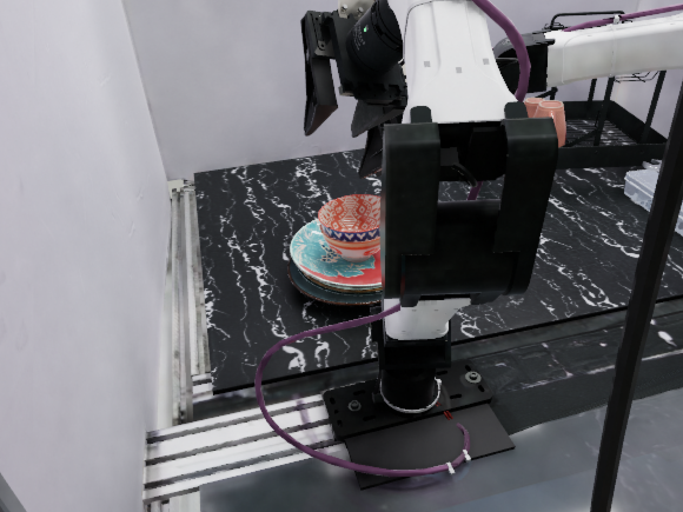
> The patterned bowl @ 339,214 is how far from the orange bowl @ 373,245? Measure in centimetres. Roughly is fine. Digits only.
10
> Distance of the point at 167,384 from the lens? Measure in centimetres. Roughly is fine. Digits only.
78
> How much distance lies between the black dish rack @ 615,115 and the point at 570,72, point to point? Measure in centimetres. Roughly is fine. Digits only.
81
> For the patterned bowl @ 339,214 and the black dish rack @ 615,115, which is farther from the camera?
black dish rack
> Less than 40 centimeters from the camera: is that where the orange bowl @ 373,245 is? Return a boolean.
false
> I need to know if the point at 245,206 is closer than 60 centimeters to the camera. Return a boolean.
false
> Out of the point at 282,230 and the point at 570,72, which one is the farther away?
point at 282,230
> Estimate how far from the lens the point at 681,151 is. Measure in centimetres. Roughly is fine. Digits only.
12
